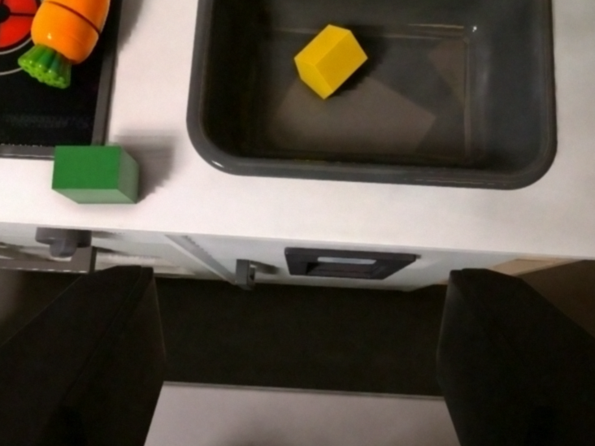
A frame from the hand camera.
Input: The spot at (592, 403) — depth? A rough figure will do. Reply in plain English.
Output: It's about 6cm away.
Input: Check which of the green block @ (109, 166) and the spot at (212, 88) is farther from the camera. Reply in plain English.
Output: It's the spot at (212, 88).
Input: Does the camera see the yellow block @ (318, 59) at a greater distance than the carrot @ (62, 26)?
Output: Yes.
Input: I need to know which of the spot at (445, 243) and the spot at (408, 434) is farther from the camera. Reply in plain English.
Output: The spot at (408, 434) is farther.
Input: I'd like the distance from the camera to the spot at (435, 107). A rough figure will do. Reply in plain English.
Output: I'd estimate 42cm.
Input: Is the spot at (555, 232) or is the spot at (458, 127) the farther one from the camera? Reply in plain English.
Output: The more distant is the spot at (458, 127).
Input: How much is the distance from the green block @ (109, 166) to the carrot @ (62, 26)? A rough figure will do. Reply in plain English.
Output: Close to 9cm.
